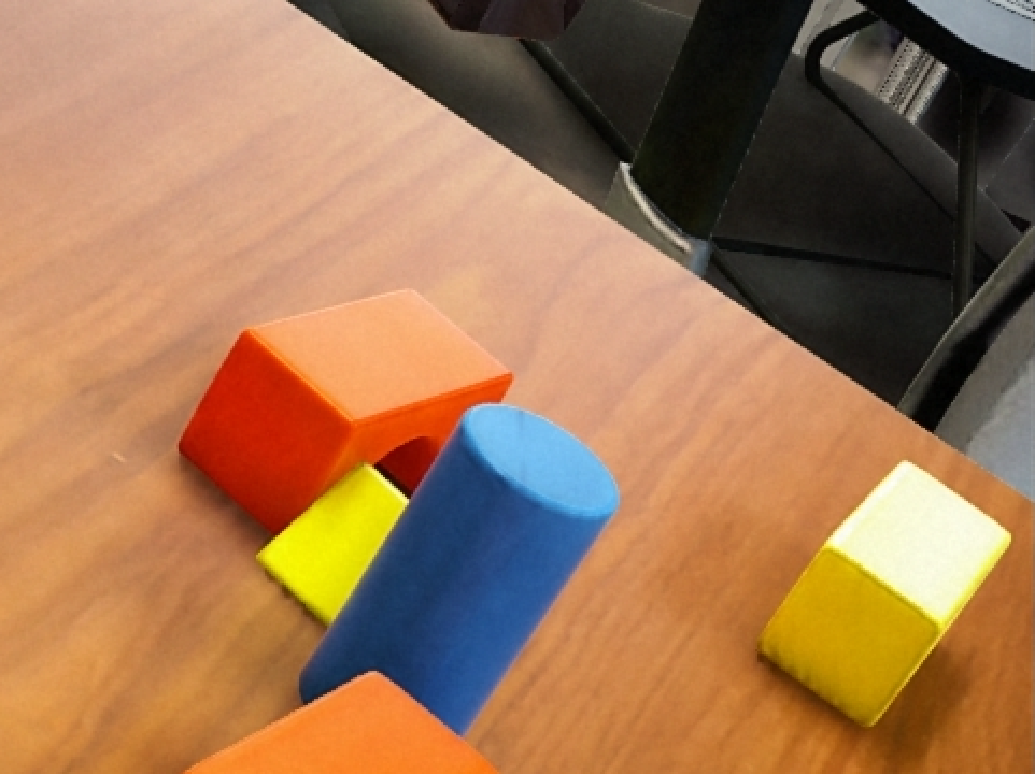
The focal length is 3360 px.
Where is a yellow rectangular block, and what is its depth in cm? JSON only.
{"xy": [889, 568], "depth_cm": 66.9}
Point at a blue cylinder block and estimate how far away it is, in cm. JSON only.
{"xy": [485, 562], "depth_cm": 55.5}
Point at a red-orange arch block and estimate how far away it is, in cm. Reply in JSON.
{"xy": [409, 375], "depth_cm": 63.2}
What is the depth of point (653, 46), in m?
1.584
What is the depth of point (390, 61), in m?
1.422
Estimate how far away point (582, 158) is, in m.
1.433
